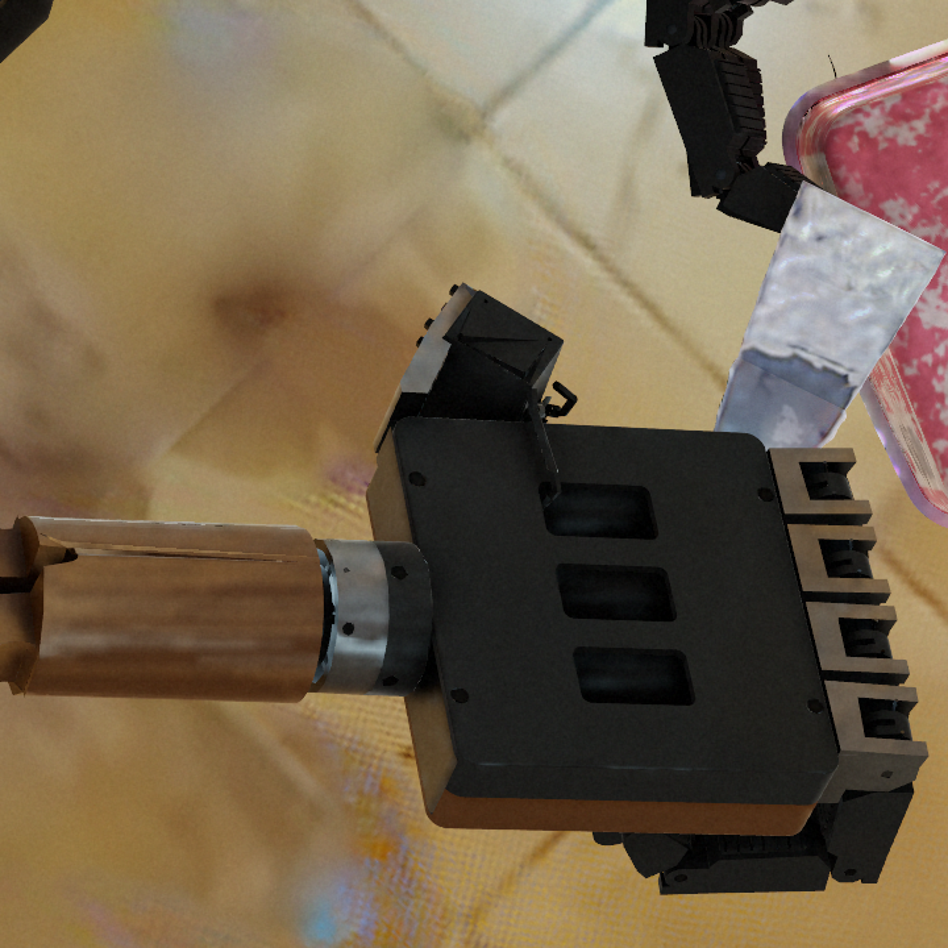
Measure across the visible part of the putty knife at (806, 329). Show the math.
Real span ≈ 4.3 cm
Opposite edges: (755, 304), (875, 363)
Span in pixels = sqrt((875 - 755)^2 + (363 - 304)^2) = 134 px
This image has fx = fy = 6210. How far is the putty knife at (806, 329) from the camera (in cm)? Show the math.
Depth = focal length * real span / span in pixels = 6210 * 4.3 / 134 = 199.3 cm
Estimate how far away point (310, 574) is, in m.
1.78
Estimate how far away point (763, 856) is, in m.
1.85
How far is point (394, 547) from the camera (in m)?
1.80
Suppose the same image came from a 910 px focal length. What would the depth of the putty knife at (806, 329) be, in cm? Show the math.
Depth = focal length * real span / span in pixels = 910 * 4.3 / 134 = 29.2 cm
